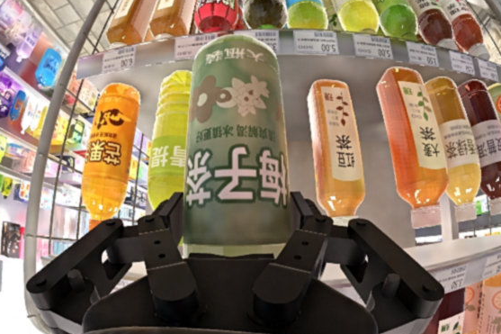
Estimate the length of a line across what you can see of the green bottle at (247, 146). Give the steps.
Physical size ≈ 5.9 cm
Edge pixels: (186, 146), (286, 146)
Size in the image = 286 - 186 = 100 px
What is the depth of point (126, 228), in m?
0.111
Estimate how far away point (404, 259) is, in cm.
7.0
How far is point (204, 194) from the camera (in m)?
0.124
